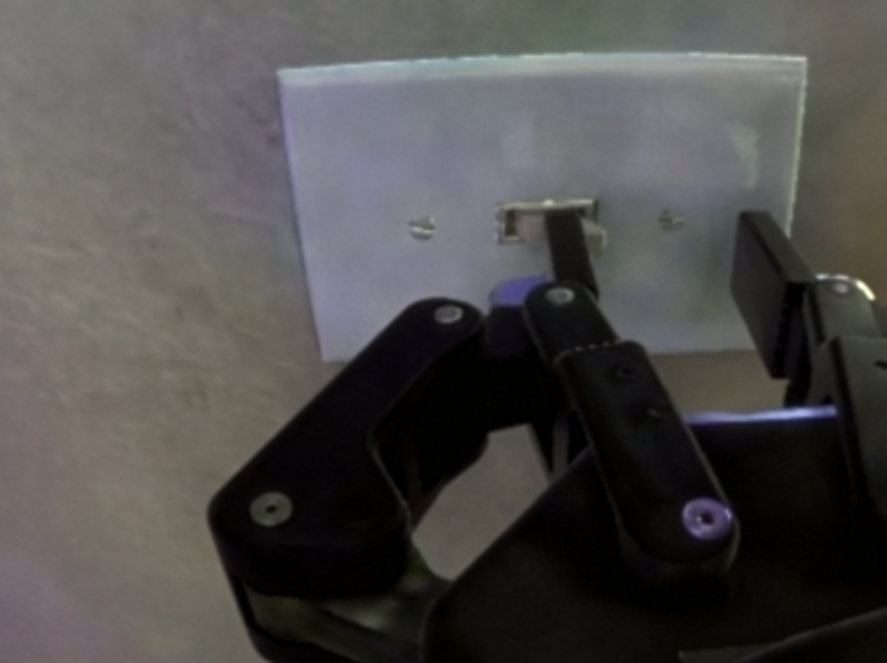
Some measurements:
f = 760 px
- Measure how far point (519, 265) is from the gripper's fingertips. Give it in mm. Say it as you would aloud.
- Thirty-five millimetres
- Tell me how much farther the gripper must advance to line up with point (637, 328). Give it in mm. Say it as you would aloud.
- Eleven millimetres
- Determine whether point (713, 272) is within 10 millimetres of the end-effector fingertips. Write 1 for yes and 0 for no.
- 0
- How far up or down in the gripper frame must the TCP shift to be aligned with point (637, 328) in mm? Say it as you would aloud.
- Twenty-seven millimetres down
